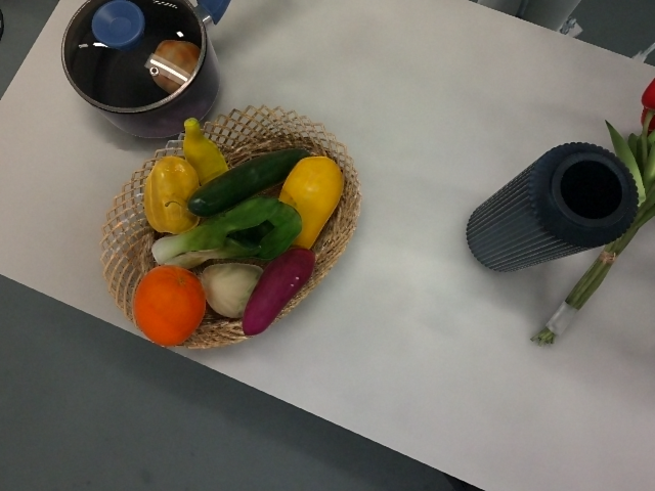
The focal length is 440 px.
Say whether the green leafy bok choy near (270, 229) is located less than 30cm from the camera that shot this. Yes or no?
no
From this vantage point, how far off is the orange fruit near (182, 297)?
45.6cm
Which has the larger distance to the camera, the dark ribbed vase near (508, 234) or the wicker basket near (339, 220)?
the wicker basket
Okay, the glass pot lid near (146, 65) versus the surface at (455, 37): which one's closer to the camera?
the glass pot lid near (146, 65)
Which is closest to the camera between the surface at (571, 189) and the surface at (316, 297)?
the surface at (571, 189)
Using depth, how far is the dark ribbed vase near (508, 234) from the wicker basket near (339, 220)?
19.5cm
